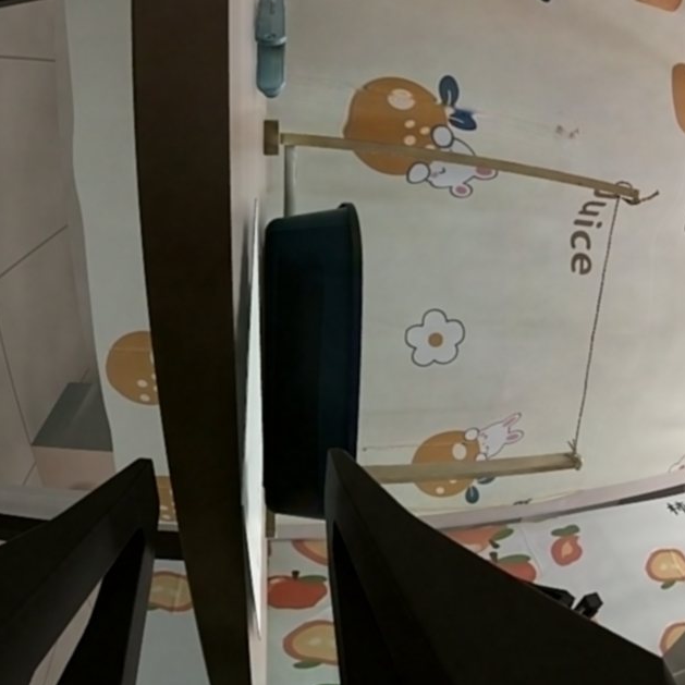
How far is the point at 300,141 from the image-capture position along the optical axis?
47.6cm

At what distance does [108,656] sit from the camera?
71 millimetres

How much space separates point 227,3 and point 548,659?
101 millimetres

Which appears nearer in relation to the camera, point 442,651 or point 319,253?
point 442,651

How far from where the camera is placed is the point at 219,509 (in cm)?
12.7

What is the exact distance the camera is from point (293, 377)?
332mm

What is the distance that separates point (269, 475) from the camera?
34.5cm

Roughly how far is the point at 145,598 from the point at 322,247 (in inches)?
10.30

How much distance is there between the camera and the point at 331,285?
0.32 metres

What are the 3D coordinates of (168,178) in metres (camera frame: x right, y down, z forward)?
(-0.032, -0.030, 0.088)

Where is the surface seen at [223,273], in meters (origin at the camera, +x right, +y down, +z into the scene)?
(-0.023, -0.013, 0.098)

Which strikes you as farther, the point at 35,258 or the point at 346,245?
the point at 35,258

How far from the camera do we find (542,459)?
712 millimetres

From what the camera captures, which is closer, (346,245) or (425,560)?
(425,560)

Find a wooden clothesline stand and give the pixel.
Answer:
[308,141]

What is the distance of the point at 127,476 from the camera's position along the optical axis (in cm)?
8.4

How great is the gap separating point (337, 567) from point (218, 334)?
0.05m

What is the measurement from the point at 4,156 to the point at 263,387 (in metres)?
1.27
